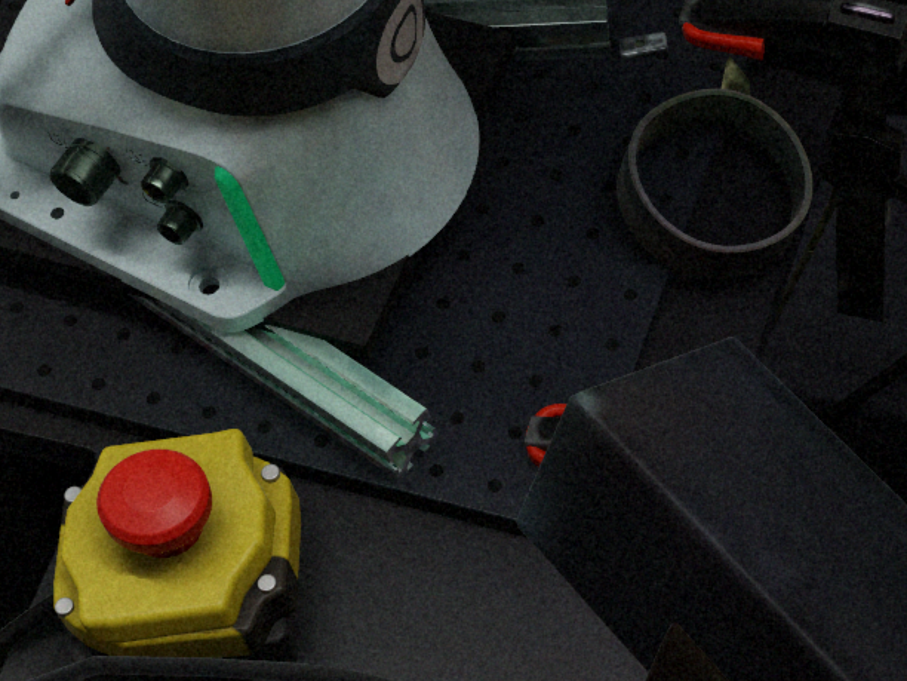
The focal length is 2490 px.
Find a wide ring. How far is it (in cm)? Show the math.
Location: (685, 251)
Edges: (650, 110), (777, 258)
Size in the image = sqrt((777 - 650)^2 + (258 - 110)^2) = 195 px
Real size: about 8.4 cm
Depth = focal length * real size / size in the image = 2490 * 8.4 / 195 = 107.3 cm
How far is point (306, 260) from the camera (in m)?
1.02
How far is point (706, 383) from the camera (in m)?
0.46
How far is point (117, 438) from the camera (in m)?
1.05
